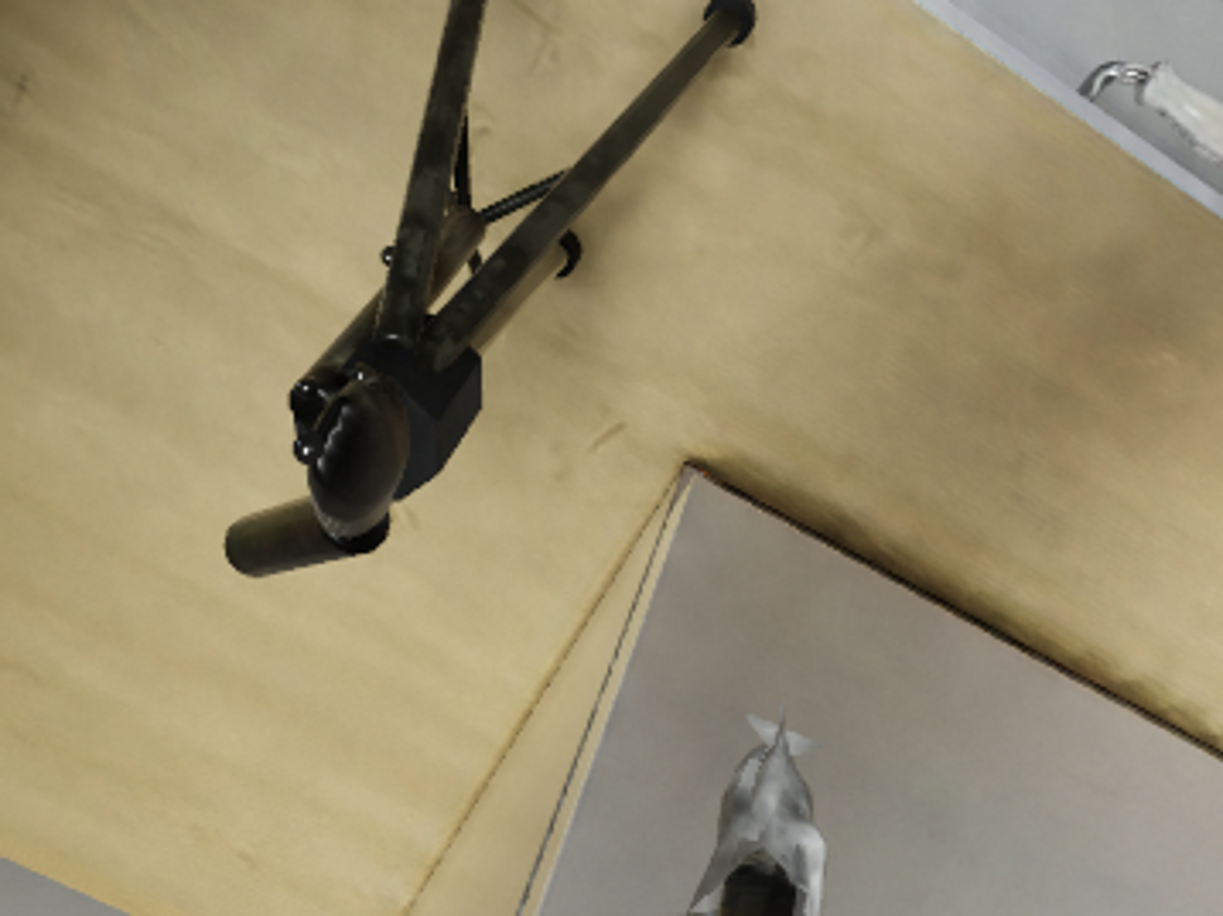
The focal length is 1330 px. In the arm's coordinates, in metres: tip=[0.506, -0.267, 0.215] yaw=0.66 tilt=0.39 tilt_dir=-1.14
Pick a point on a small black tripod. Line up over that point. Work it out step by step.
Small black tripod: pixel (360, 405)
Where the gripper would land: (1036, 91)
Gap right in the image ≈ -0.138 m
Gap up in the image ≈ -0.002 m
Image right, in the arm's axes = (cos(yaw), sin(yaw)) = (cos(0.66), sin(0.66)) = (0.790, 0.613)
Image up, in the arm's axes = (-sin(yaw), cos(yaw)) = (-0.613, 0.790)
Move = gap right × image right + gap up × image up = -0.138 × (0.790, 0.613) + (-0.002) × (-0.613, 0.790) = (-0.108, -0.086) m
Target = tip + move = (0.506, -0.267) + (-0.108, -0.086) = (0.398, -0.353) m
Distance to move = √((-0.108)² + (-0.086)²) = 0.138 m
Already lined up (within 0.02 m)? 0.138 ≥ 0.02, so no
